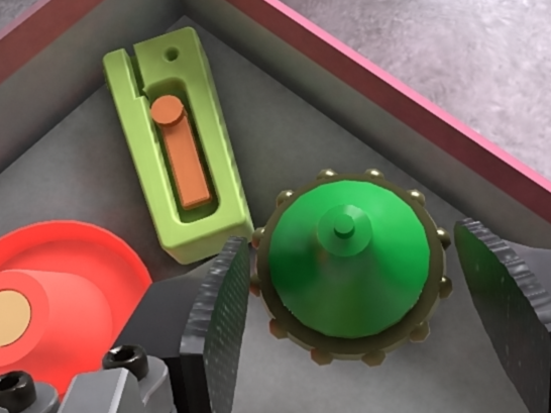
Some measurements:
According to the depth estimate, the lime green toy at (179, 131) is 7.0 in from the camera.
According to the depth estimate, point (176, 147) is 6.9 in from the camera.
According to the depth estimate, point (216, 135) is 6.8 in from the camera.
